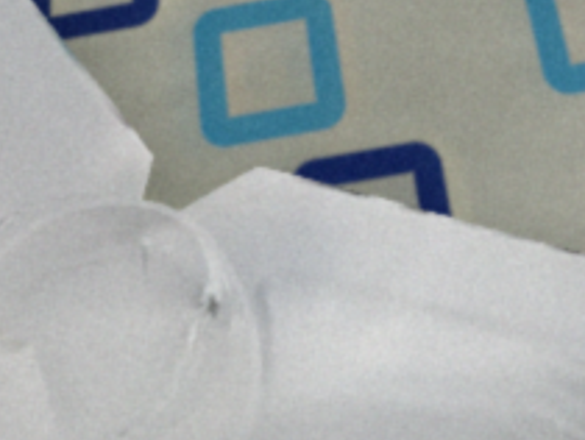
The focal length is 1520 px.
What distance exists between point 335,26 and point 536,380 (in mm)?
137

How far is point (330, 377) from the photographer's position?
1.192ft

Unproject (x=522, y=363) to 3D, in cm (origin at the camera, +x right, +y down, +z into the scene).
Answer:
(5.5, 3.4, 36.1)

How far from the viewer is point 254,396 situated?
14.22 inches

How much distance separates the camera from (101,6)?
18.46 inches

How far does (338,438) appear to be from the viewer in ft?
1.194

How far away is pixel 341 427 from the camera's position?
14.32 inches

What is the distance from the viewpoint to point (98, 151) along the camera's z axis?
404mm

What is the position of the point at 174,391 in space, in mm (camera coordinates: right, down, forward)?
(-28, 40, 362)

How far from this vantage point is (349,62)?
0.441 metres

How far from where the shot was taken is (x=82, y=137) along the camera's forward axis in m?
0.408

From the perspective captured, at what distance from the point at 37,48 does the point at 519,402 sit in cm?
17.3

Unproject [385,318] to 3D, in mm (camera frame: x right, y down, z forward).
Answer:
(22, 23, 361)

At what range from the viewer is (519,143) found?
0.416m
